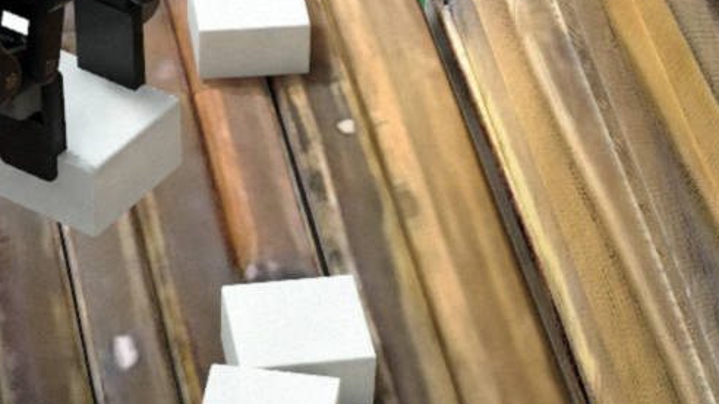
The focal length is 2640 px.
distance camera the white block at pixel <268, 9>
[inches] 43.8
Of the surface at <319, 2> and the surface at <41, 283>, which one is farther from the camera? surface at <319, 2>
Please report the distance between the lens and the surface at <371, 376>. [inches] 37.5
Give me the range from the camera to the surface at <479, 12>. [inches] 44.8
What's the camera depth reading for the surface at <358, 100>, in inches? 43.9
